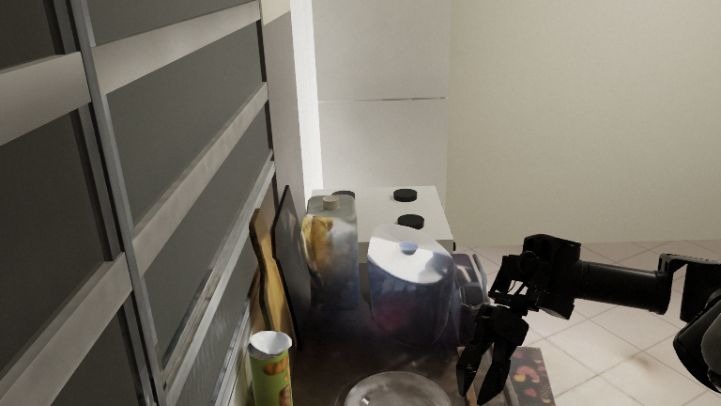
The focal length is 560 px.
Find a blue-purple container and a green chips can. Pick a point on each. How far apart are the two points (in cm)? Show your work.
Blue-purple container: pixel (407, 286), depth ~ 130.7 cm
Green chips can: pixel (267, 371), depth ~ 105.7 cm
Offset across the image ~ 31.5 cm
Depth offset = 130.7 - 105.7 = 25.0 cm
Total distance = sqrt(offset across the image**2 + depth offset**2) = sqrt(31.5**2 + 25.0**2) = 40.2 cm
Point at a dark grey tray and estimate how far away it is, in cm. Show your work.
Location: (296, 278)
Opposite edges: (279, 204), (304, 339)
Size in the image = sqrt((304 - 279)**2 + (339 - 204)**2) = 137 px
True size ~ 35.4 cm
Distance = focal length * true size / size in the image = 560 * 35.4 / 137 = 144.7 cm
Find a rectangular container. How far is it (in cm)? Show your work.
Location: (334, 247)
Opposite edges: (328, 195), (331, 311)
Size in the image = sqrt((331 - 328)**2 + (311 - 195)**2) = 116 px
True size ~ 32.3 cm
Distance = focal length * true size / size in the image = 560 * 32.3 / 116 = 155.9 cm
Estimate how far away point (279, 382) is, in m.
1.076
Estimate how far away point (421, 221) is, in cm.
205.7
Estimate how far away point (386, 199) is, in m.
2.319
